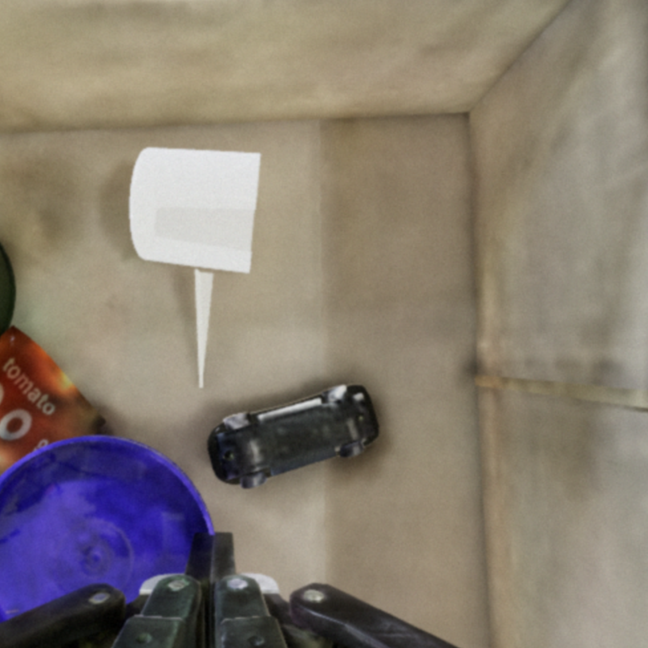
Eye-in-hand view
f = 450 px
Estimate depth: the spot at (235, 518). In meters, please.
Close to 0.19 meters.
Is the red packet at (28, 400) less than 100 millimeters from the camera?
No.
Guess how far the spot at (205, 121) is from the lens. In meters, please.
Roughly 0.21 meters.
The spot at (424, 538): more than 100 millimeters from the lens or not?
Yes.
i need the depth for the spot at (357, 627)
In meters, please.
0.10 meters, roughly.
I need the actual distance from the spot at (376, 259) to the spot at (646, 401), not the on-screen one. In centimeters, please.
About 11 centimeters apart.
